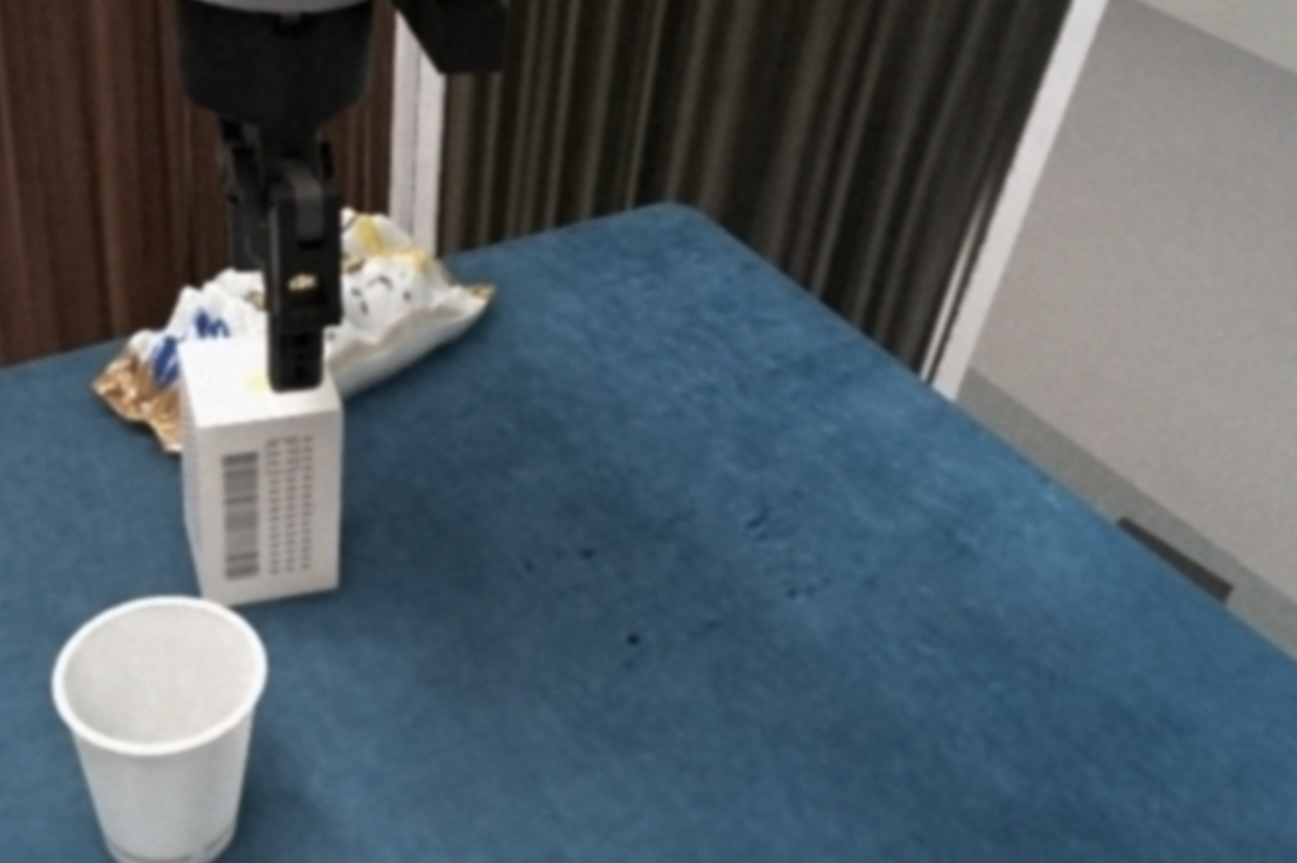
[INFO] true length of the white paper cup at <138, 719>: 10.3 centimetres.
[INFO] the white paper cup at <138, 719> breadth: 7.2 centimetres.
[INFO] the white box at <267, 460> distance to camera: 64.7 centimetres.
